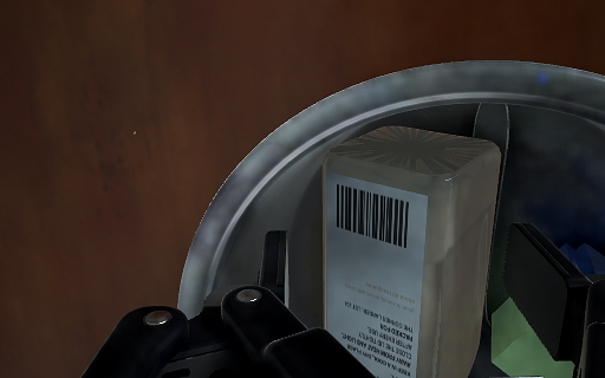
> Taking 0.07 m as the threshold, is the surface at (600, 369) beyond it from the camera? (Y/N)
Y
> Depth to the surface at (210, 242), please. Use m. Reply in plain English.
Along the camera's viewing axis, the surface at (210, 242) is 0.14 m out.
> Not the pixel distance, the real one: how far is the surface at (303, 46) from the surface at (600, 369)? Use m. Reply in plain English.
The distance separating the surface at (303, 46) and the surface at (600, 369) is roughly 0.15 m.
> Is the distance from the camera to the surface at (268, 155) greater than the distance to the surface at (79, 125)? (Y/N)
N
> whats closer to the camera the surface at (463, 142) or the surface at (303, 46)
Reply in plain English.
Checking the surface at (463, 142) against the surface at (303, 46), the one with less depth is the surface at (463, 142).
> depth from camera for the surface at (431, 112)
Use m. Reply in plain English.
The depth of the surface at (431, 112) is 0.19 m.
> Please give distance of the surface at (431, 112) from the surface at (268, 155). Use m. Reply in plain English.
The distance of the surface at (431, 112) from the surface at (268, 155) is about 0.08 m.
